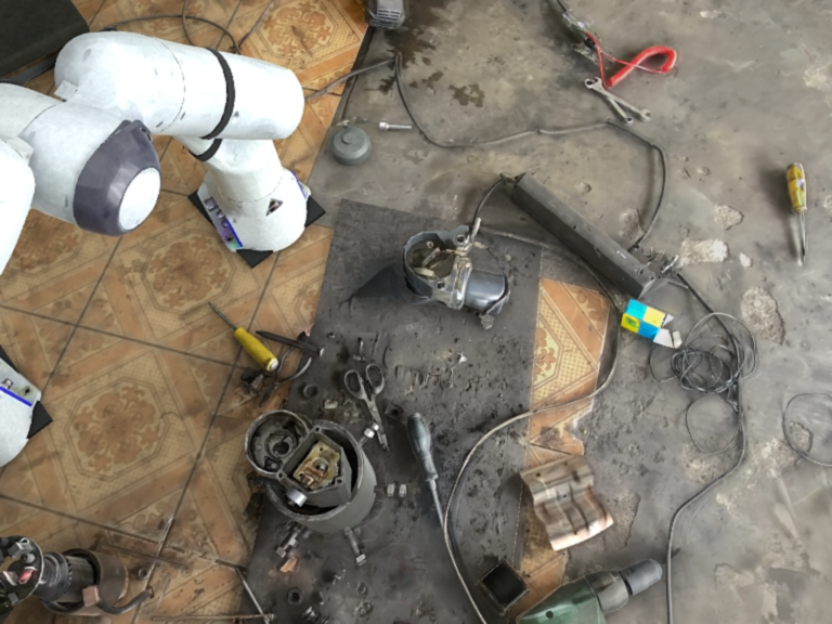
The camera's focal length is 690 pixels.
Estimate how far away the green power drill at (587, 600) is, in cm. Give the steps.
True span ≈ 19.8 cm
Edges: (515, 619), (649, 585)
Span in pixels = √((649 - 515)² + (619 - 585)²) = 138 px
Depth = focal length × true span / span in pixels = 690 × 19.8 / 138 = 99.0 cm
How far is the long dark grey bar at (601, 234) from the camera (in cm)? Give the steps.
True span ≈ 29.5 cm
Edges: (526, 172), (655, 279)
Span in pixels = √((655 - 526)² + (279 - 172)²) = 168 px
Depth = focal length × true span / span in pixels = 690 × 29.5 / 168 = 121.2 cm
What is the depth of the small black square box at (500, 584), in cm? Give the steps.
True span ≈ 5.6 cm
Edges: (488, 571), (516, 603)
Span in pixels = √((516 - 488)² + (603 - 571)²) = 43 px
Depth = focal length × true span / span in pixels = 690 × 5.6 / 43 = 89.9 cm
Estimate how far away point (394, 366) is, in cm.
114.9
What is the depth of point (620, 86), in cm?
138.2
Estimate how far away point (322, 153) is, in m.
1.339
